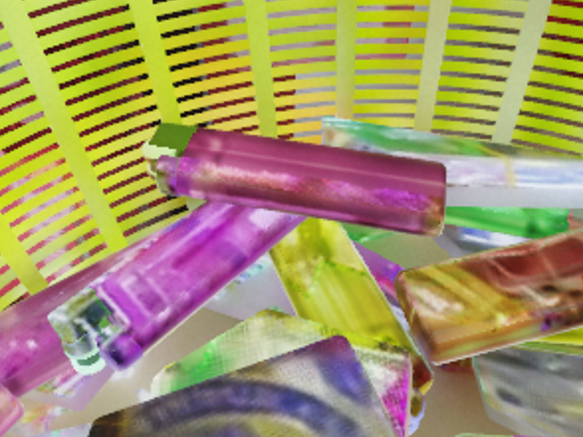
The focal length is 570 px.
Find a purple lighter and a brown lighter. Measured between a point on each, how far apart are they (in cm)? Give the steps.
Purple lighter: at (191, 277), depth ~ 13.2 cm
Brown lighter: at (457, 318), depth ~ 12.0 cm
Difference across the image ~ 5.8 cm
Depth difference = 13.2 - 12.0 = 1.2 cm
Total distance = sqrt(difference across the image**2 + depth difference**2) = sqrt(5.8**2 + 1.2**2) = 5.9 cm
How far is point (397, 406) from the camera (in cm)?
11.1
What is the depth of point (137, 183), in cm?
17.2
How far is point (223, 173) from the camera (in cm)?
14.0
